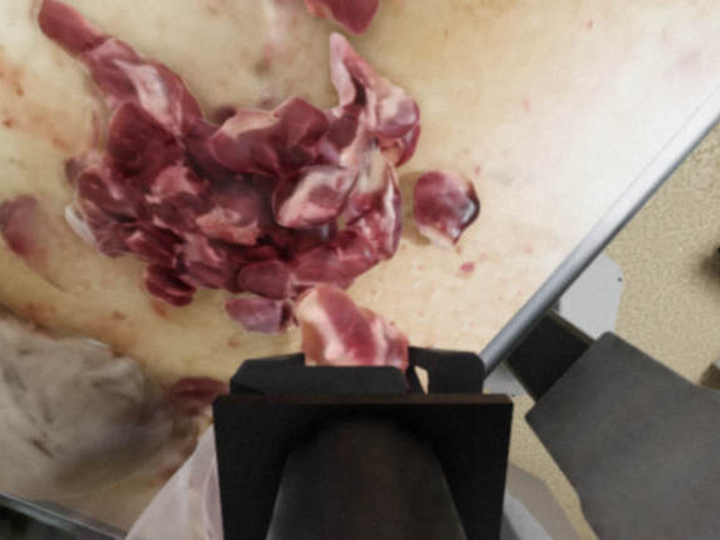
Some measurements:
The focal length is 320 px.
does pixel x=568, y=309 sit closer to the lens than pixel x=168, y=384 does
no

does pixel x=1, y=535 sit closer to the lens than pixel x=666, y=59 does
no

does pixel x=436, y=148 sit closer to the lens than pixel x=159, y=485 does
yes

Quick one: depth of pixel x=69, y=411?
about 10.3 inches

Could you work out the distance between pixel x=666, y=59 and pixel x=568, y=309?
about 25.5 inches

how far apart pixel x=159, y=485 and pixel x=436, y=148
about 17.1 inches

